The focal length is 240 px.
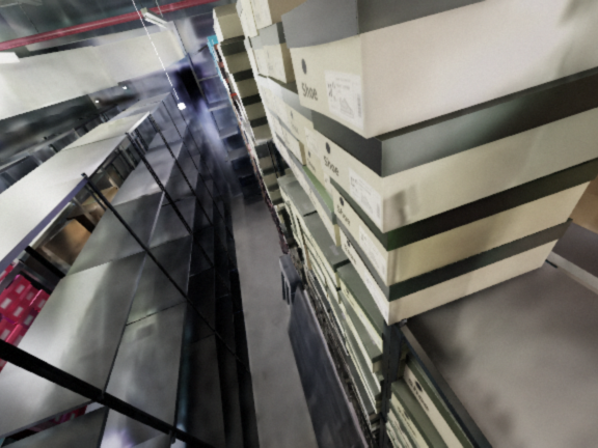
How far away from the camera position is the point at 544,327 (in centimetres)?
39.5

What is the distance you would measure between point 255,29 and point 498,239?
2.755 feet

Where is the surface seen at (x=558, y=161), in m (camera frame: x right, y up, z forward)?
(0.334, 0.081, 0.305)

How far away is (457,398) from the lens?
346 millimetres

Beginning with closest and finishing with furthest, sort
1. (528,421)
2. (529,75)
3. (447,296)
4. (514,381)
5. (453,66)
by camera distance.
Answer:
(453,66) → (529,75) → (528,421) → (514,381) → (447,296)

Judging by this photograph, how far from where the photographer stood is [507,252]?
1.324 feet

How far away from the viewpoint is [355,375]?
107.5 centimetres

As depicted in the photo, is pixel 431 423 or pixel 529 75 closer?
pixel 529 75

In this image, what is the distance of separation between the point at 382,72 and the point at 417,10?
44 millimetres

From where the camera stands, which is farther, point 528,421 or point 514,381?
point 514,381

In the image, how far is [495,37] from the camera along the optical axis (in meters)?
0.208

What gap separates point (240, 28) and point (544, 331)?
5.404 feet

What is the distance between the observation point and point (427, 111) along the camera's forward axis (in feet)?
0.757

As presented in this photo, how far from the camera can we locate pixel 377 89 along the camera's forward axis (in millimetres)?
207

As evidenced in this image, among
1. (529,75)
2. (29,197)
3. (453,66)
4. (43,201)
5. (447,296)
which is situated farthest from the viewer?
(29,197)

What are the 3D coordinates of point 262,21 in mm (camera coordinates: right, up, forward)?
(-92, 530, 635)

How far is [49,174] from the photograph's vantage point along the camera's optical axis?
1.643 m

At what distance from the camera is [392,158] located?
0.234 meters

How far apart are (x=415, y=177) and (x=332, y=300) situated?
0.996m

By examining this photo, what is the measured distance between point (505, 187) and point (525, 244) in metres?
0.176

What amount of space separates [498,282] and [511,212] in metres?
0.195

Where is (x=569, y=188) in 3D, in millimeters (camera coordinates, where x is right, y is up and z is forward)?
(394, 52, 344)

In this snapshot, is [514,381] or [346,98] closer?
[346,98]
